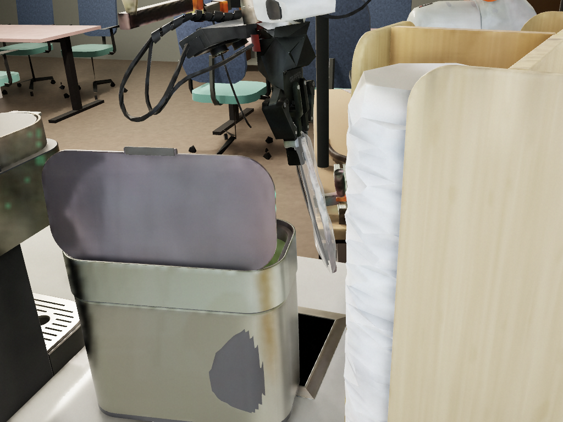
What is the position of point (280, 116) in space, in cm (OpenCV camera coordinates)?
(-0.2, -11.2, 68.4)

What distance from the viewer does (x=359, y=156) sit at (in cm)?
31.9

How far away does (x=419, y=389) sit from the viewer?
343 mm

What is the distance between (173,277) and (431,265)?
34.7cm

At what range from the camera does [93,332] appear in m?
0.647

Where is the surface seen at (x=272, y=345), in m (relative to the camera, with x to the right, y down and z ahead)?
(-0.009, 0.145, 0.624)

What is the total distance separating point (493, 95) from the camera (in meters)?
0.255

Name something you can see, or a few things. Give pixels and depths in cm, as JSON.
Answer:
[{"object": "clear plastic packet", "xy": [306, 166], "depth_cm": 74.6}, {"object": "metallic bin", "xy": [163, 340], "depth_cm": 63.3}]

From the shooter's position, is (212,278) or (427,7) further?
(427,7)

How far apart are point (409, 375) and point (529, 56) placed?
18.9cm

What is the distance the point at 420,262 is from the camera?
30.9 cm

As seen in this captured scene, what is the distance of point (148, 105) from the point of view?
660 millimetres

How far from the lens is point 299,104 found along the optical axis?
2.337ft

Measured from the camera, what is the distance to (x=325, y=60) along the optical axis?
4.628 feet

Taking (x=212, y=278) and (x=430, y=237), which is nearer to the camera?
(x=430, y=237)

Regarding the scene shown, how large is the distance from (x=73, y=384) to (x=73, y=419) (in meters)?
0.064

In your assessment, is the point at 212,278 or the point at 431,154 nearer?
the point at 431,154

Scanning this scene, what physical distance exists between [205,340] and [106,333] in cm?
11.6
